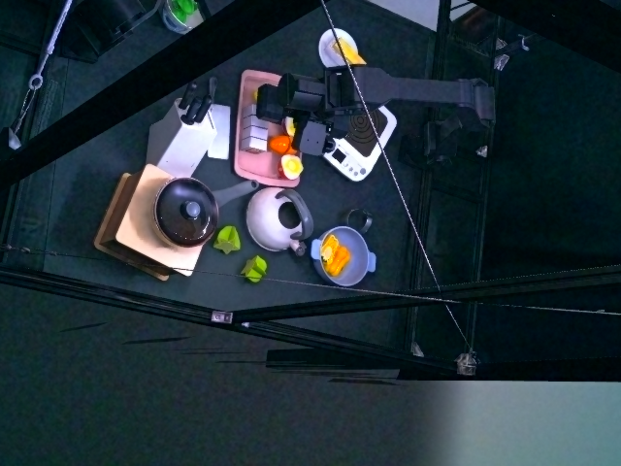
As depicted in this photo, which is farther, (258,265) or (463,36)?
(463,36)

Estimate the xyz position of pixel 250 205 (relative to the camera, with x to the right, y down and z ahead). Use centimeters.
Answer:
(-11.4, -5.3, 181.7)

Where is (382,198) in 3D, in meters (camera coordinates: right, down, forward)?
(0.154, -0.073, 2.020)

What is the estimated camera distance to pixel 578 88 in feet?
6.596

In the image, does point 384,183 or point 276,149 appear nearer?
point 276,149

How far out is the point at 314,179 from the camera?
1.931 m

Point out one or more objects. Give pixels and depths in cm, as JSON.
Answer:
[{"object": "toy lid", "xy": [190, 216], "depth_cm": 157.6}, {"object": "toy kettle", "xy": [268, 216], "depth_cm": 178.8}, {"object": "toy saucepan", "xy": [223, 195], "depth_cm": 164.6}, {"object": "blue bowl", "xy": [365, 257], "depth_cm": 191.7}]

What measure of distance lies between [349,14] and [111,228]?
74.6cm

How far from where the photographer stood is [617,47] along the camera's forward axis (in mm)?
471

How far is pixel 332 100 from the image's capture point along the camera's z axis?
157.6 centimetres

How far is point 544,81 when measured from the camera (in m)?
2.101

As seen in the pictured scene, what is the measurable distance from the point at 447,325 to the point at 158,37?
2.854 feet

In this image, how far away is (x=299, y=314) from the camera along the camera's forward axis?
1.542 meters

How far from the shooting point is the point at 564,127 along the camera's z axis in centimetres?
204.9

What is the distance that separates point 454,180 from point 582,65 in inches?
14.51

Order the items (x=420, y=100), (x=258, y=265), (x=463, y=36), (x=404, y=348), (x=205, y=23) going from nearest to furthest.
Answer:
(x=205, y=23) → (x=420, y=100) → (x=258, y=265) → (x=404, y=348) → (x=463, y=36)

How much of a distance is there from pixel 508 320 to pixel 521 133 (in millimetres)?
441

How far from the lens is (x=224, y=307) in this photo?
5.850 ft
